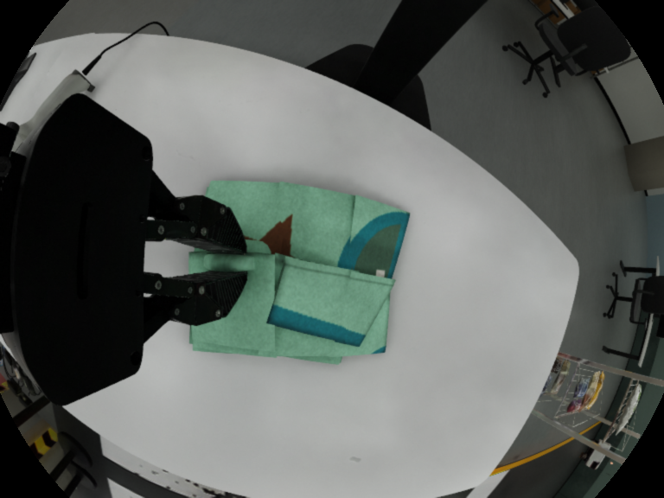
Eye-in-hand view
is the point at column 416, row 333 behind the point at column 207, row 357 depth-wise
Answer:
Yes.
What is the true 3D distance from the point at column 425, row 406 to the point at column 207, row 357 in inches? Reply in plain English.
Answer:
Around 11.5 inches.
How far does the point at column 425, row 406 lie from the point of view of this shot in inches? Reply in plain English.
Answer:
It's 11.3 inches away.
